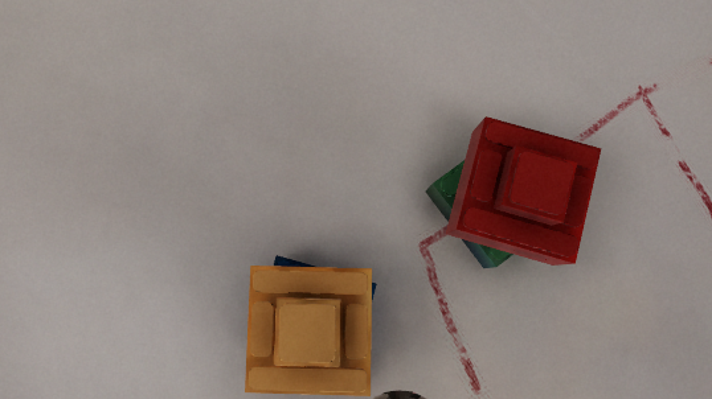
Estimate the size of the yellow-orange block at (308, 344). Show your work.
Real span ≈ 3.2 cm
Edges: (307, 394), (311, 267)
Apparent span = √((311 − 307)² + (394 − 267)²) = 127 px
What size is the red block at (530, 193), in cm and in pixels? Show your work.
Real span ≈ 3.5 cm
Edges: (460, 174), (587, 209)
Apparent span = √((587 − 460)² + (209 − 174)²) = 132 px
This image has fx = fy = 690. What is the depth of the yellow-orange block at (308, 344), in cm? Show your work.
Distance = focal length × real span / apparent span = 690 × 3.2 / 127 = 17.4 cm
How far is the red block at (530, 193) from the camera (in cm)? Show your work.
Distance = focal length × real span / apparent span = 690 × 3.5 / 132 = 18.3 cm
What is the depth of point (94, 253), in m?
0.231
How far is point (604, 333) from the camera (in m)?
0.223
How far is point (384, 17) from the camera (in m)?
0.245
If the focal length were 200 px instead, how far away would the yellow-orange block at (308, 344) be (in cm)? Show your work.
Distance = focal length × real span / apparent span = 200 × 3.2 / 127 = 5.0 cm
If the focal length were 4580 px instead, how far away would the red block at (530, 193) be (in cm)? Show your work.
Distance = focal length × real span / apparent span = 4580 × 3.5 / 132 = 121.4 cm
